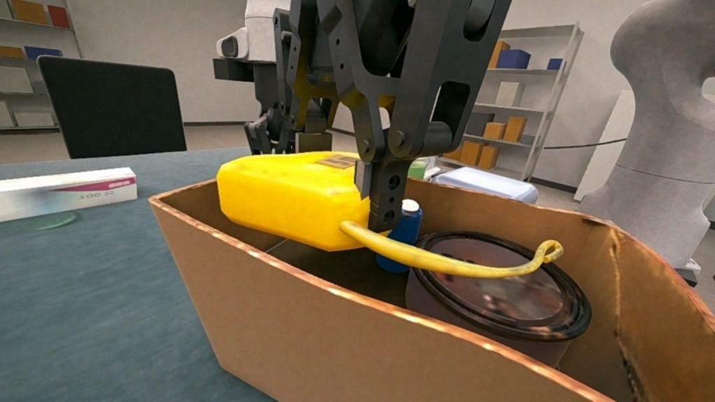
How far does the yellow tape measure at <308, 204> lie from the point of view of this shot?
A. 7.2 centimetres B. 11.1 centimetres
B
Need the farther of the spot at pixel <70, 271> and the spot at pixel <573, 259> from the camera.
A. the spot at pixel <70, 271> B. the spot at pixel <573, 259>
A
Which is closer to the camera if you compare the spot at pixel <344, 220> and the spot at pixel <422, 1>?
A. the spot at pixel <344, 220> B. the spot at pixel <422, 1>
B
